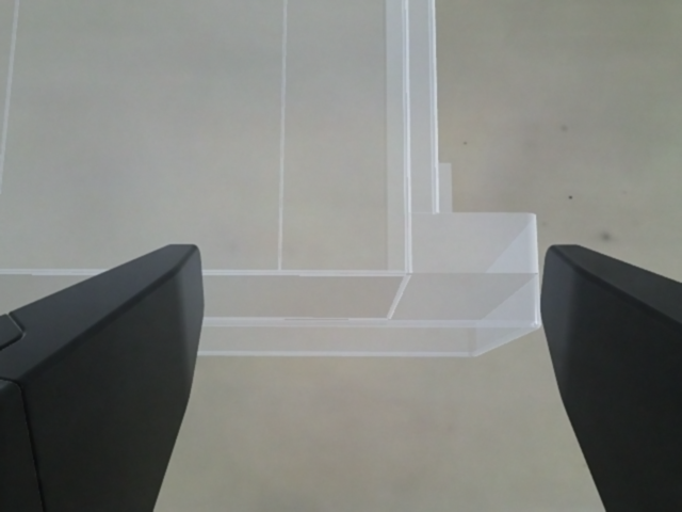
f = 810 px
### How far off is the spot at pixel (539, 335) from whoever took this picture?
353 mm

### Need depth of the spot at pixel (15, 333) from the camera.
72 mm

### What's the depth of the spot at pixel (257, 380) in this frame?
350 mm

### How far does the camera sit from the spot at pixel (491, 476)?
340 mm

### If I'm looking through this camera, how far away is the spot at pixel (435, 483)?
340 mm

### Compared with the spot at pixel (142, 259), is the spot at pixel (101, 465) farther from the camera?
No

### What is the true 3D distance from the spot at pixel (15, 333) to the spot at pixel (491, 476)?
296 mm

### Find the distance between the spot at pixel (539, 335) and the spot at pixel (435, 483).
78 mm

